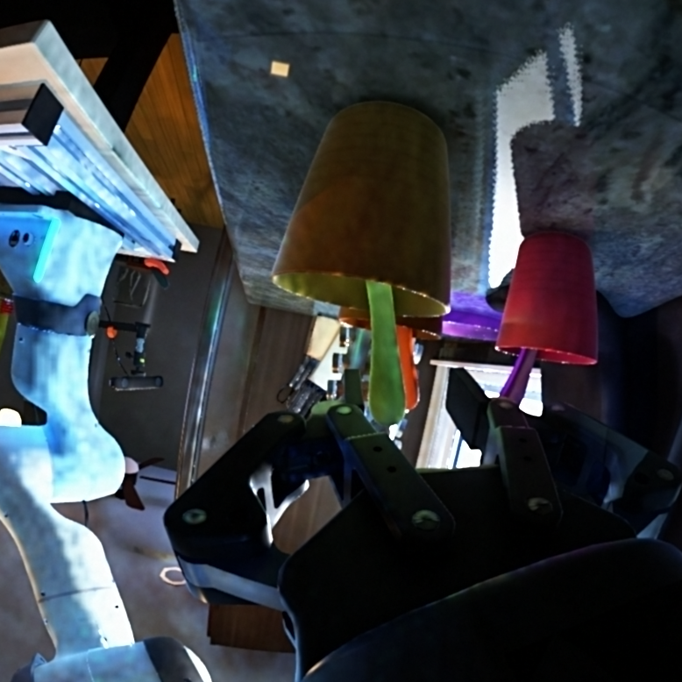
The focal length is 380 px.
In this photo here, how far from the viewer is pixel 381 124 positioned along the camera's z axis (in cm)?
13.4

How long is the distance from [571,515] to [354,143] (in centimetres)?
14.2

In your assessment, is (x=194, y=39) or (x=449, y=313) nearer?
(x=194, y=39)

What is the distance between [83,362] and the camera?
41.4 centimetres

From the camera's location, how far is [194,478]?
1.135 meters

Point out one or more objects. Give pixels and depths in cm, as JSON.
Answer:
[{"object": "plastic knife", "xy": [385, 394], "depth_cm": 21.1}]

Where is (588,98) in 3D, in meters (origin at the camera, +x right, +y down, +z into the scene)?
(0.097, -0.092, 0.104)

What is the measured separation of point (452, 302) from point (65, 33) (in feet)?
3.113

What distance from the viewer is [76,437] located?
39.8cm

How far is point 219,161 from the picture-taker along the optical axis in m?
0.226

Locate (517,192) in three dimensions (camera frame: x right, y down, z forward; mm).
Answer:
(105, -86, 196)

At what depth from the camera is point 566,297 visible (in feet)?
0.700

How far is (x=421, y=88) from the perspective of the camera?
0.129 meters

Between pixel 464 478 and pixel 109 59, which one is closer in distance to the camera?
pixel 464 478

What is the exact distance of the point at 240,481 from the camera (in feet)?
0.275

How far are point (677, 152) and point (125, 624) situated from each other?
24.16 inches

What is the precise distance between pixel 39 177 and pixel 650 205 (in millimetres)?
527

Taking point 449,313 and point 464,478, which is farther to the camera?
point 449,313
